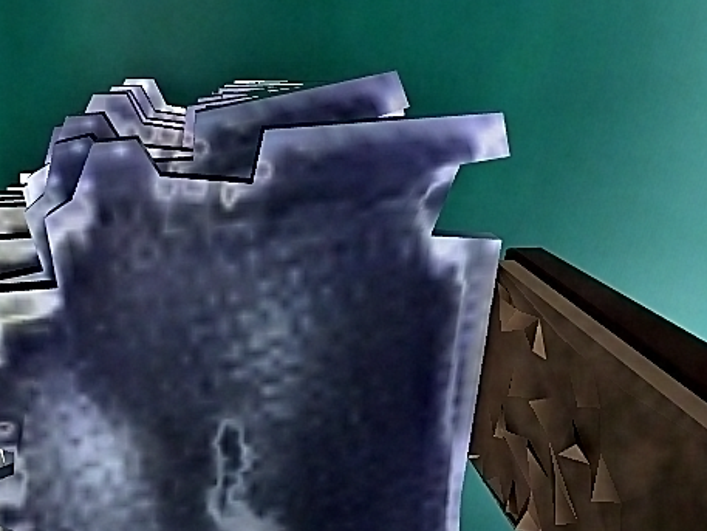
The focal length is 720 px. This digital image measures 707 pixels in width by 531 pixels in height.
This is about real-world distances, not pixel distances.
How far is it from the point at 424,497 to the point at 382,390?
0.014 m

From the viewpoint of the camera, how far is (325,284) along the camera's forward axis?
6.9 cm

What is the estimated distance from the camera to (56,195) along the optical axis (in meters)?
0.072

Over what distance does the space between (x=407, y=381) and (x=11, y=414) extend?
0.040 metres

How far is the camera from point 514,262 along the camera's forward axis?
0.241ft

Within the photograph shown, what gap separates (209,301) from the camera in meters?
0.067

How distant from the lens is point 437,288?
72mm

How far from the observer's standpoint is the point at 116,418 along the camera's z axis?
6.9cm

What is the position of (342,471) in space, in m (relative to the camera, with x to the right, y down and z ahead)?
(-0.002, 0.022, 0.076)

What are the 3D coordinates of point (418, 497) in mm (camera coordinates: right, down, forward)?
(6, 25, 79)

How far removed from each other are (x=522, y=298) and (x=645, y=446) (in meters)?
0.020

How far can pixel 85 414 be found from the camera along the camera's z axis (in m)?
0.068

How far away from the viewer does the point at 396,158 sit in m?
0.066

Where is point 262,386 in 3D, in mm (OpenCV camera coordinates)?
(-10, 12, 71)

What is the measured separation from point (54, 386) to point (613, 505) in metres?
0.048

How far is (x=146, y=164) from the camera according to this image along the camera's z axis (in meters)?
0.061
